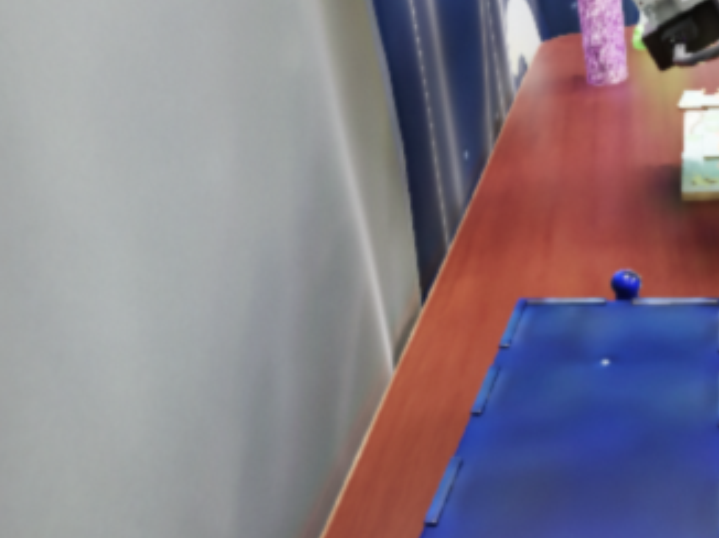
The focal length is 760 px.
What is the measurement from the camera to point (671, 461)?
184 mm

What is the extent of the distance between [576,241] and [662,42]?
0.112 metres

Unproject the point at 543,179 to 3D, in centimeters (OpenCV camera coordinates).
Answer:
(12.3, -5.8, 48.0)

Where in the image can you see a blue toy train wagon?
[601, 512]

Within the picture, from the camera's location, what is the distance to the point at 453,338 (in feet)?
1.119

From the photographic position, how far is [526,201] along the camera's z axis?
1.496 feet

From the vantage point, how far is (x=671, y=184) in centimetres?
42.9

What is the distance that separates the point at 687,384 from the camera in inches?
8.17

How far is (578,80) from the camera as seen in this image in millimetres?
669

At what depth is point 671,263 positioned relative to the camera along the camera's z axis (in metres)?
0.350

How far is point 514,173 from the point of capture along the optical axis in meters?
0.502

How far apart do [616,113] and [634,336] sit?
37.7 centimetres

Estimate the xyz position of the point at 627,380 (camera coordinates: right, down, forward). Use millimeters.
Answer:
(81, 33, 216)
